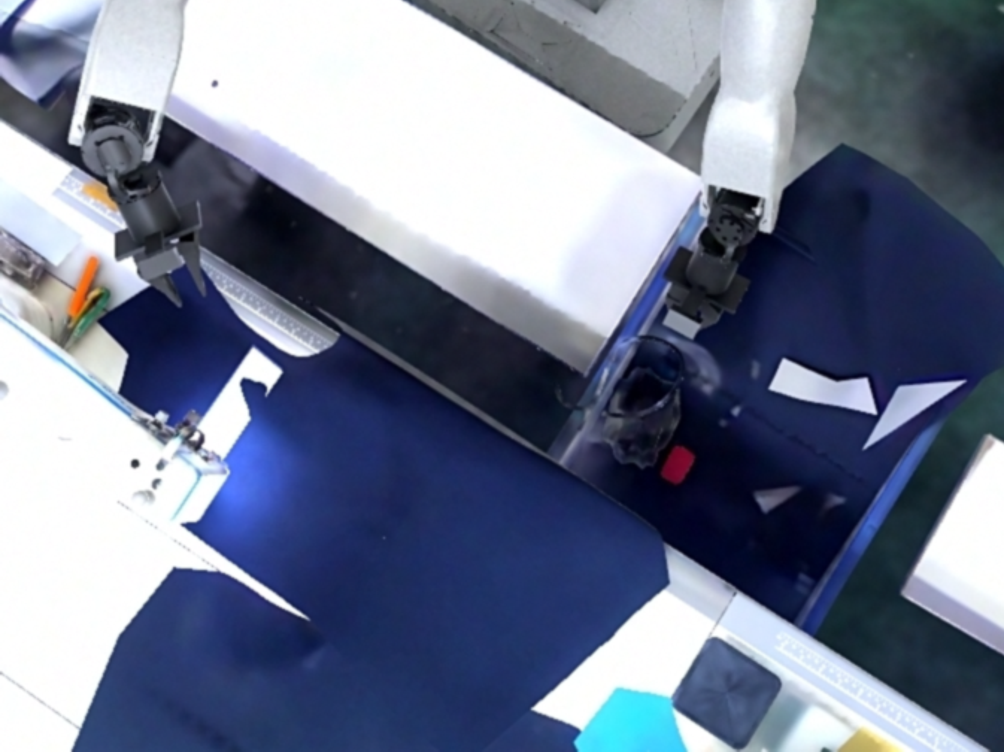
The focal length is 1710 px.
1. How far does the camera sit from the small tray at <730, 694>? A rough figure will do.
6 ft
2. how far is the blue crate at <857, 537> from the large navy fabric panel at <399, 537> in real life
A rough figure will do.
2 ft
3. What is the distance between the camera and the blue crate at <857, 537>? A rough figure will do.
7 ft
